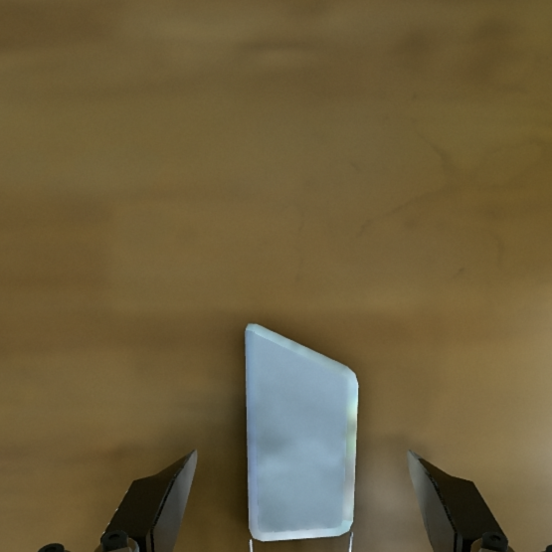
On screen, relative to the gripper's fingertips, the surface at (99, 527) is lower.
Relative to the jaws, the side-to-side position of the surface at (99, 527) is 8 centimetres to the left.
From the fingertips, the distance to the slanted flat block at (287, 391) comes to 2 centimetres.
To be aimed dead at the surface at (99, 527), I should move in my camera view down.
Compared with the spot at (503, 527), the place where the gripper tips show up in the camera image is higher.
